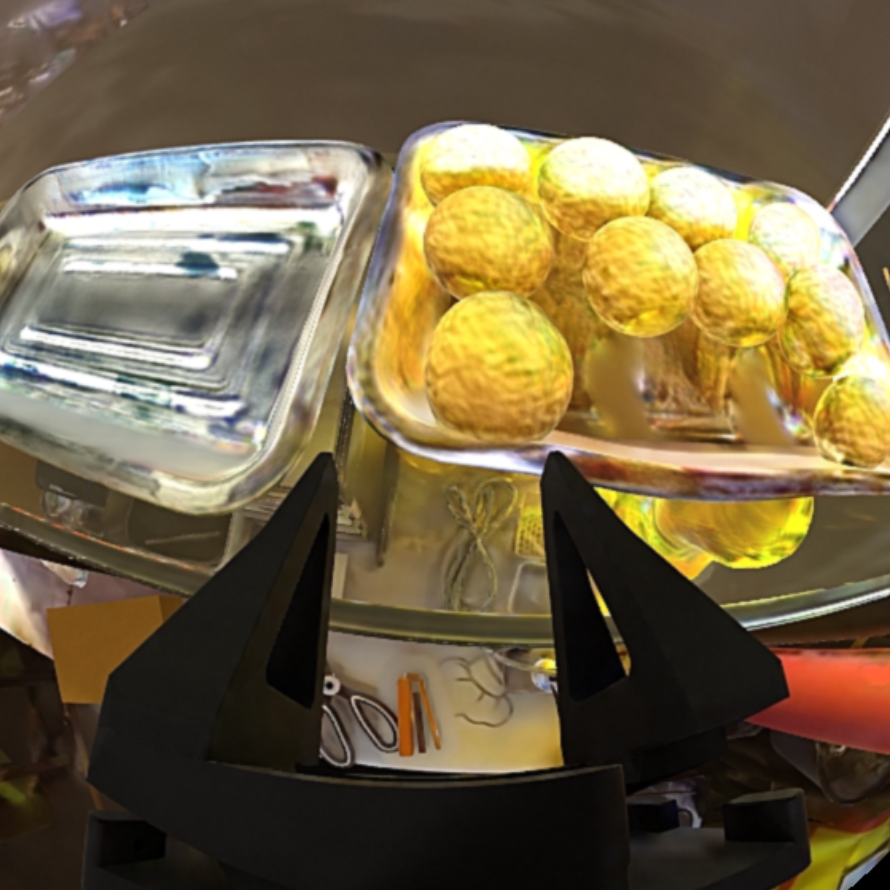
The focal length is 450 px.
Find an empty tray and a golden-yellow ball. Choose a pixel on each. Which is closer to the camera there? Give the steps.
Empty tray: pixel (83, 347), depth: about 20.4 cm
Golden-yellow ball: pixel (523, 382), depth: about 13.8 cm
Depths: 13.8 < 20.4
Closer to the camera: golden-yellow ball
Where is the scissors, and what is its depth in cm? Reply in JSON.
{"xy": [330, 688], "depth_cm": 42.0}
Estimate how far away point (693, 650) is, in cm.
5.0
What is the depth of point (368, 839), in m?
0.033
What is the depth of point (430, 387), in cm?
15.6
